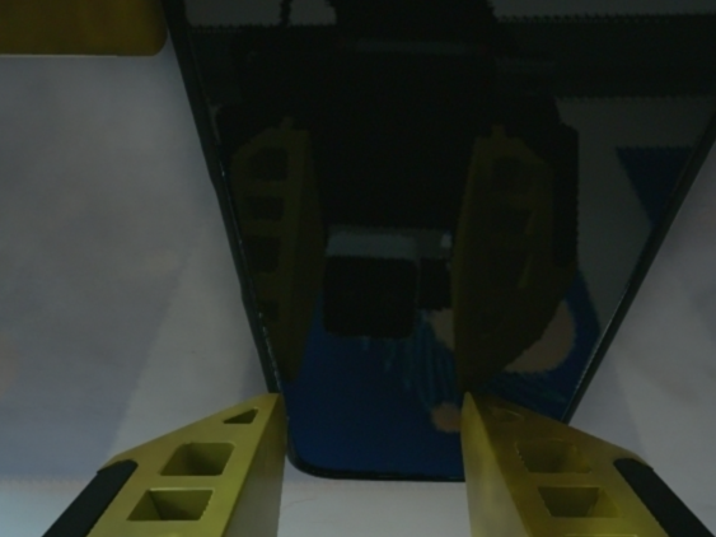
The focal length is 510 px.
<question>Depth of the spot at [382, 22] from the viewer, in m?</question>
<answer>About 0.063 m.</answer>
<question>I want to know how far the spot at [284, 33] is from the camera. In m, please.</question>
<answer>About 0.065 m.</answer>
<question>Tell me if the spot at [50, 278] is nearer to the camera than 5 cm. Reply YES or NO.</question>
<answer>NO.</answer>
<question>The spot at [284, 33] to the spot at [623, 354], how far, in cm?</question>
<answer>About 10.6 cm.</answer>
